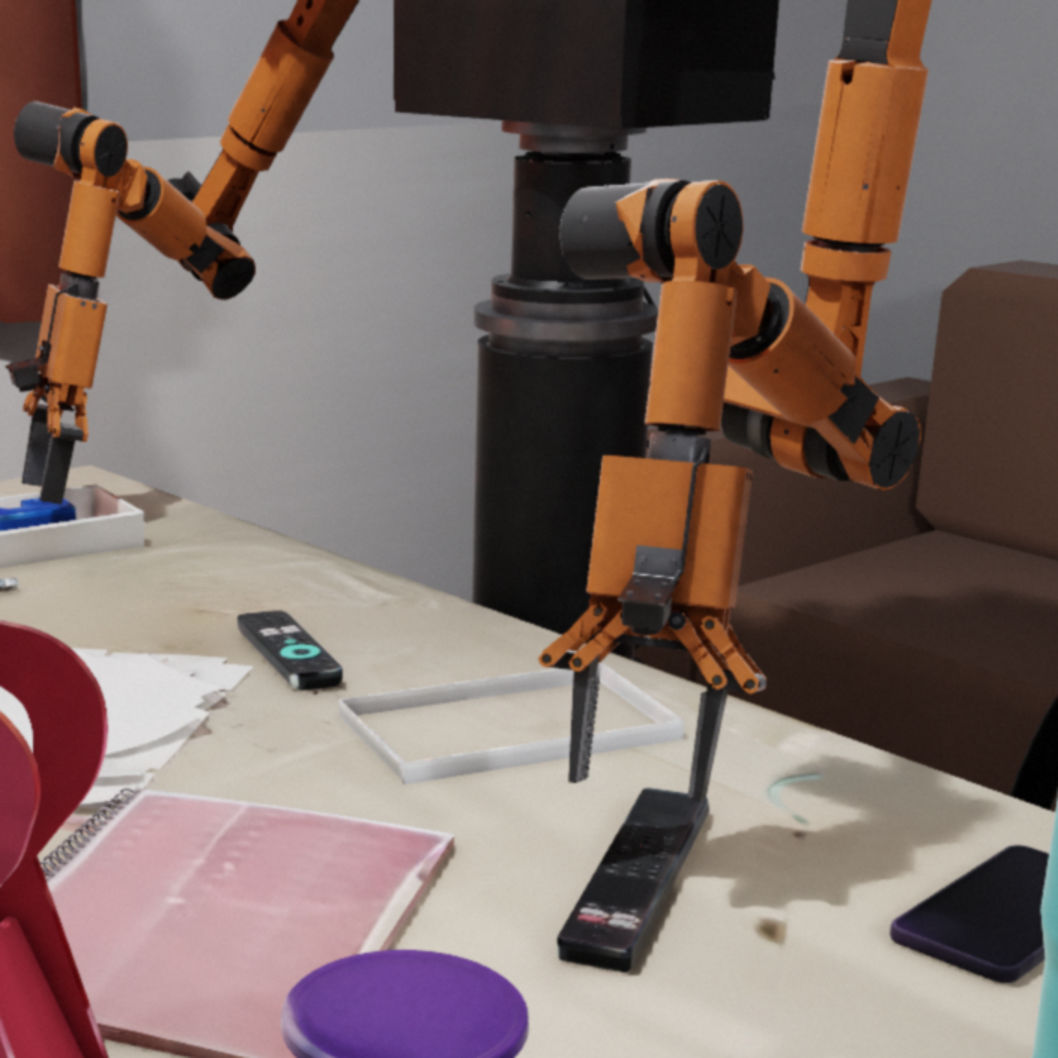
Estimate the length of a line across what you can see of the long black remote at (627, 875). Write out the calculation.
True size ≈ 4.7 cm
Edge pixels: (600, 862), (667, 895)
Size in the image = sqrt((667 - 600)^2 + (895 - 862)^2) = 75 px
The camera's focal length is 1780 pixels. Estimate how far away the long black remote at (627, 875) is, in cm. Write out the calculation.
Depth = focal length * true size / size in the image = 1780 * 4.7 / 75 = 111.5 cm
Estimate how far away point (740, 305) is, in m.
1.104
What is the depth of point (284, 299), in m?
2.633
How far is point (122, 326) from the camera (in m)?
2.476
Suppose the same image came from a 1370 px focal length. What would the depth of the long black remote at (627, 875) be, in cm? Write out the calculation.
Depth = focal length * true size / size in the image = 1370 * 4.7 / 75 = 85.9 cm
